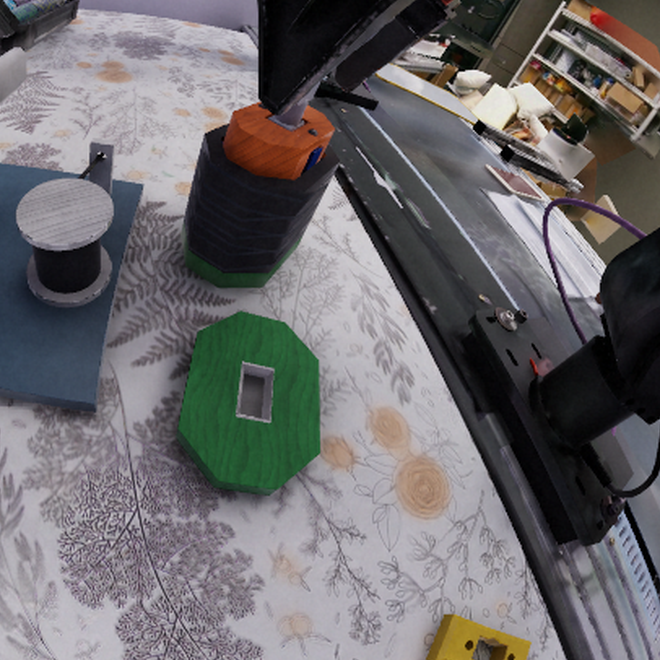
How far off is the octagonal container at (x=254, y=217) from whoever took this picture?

19.6 cm

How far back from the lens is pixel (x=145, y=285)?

21.3 cm

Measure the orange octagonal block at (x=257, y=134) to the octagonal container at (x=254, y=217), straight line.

4.4 cm

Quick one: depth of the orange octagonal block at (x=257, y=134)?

17.2 cm

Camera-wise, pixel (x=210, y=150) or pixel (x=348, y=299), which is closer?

Pixel (x=210, y=150)

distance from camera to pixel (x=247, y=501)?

17.0 cm

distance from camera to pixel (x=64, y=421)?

15.0 cm

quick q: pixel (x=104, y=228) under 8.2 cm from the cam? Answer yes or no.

No

